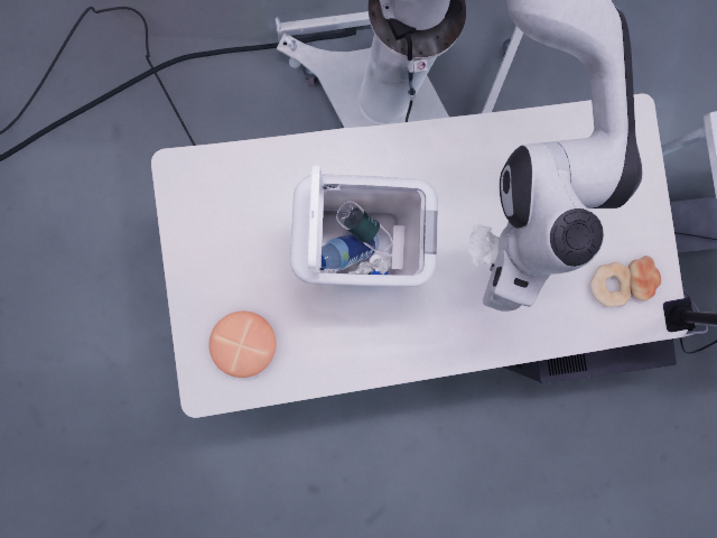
[request] For this image, determine the depth of the ring bread at (597, 283). Use a full sentence.
[reply] From the viewpoint of this photo, the ring bread at (597, 283) is 1.35m away.
[request] is the orange brown bread at (645, 290) closer than 1m to the camera
[reply] no
[request] Say which is nearer to the lens: the white crumpled tissue at (474, 239) or the point at (126, 327). Use a full sentence.
[reply] Comparing how far the white crumpled tissue at (474, 239) and the point at (126, 327) are from the camera, the nearer is the white crumpled tissue at (474, 239).
[request] The point at (521, 481) vs the point at (394, 201): is the first one nearer the camera?
[reply] no
[request] How far away from the viewer does the point at (397, 260) sit? Tell me briefly.
[reply] The point at (397, 260) appears at a camera distance of 1.25m.
[request] Find the distance between the point at (416, 195) and the white crumpled tissue at (474, 239). Reply in plain English.
[reply] Straight-line distance, the point at (416, 195) to the white crumpled tissue at (474, 239): 0.16m.
[request] The point at (164, 126) vs the point at (416, 195), which is nearer the lens? Use a full sentence.
[reply] Comparing the point at (164, 126) and the point at (416, 195), the smaller distance from the camera belongs to the point at (416, 195).
